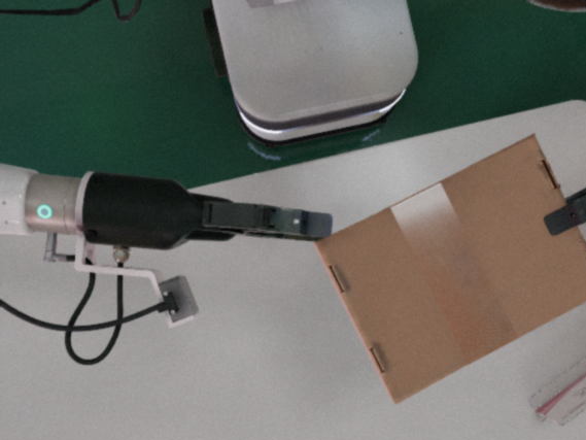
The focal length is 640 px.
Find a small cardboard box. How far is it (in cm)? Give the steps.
Position in the image: (502, 256)
Opposite edges: (352, 324), (547, 227)
Span in pixels = √((547 − 352)² + (324 − 227)²) = 218 px
Real span ≈ 21.6 cm
Depth = focal length × real span ÷ span in pixels = 640 × 21.6 ÷ 218 = 63.4 cm
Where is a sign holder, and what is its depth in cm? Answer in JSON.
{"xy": [578, 395], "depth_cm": 103.4}
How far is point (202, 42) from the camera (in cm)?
170.0
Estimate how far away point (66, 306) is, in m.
1.037
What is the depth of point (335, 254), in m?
0.625
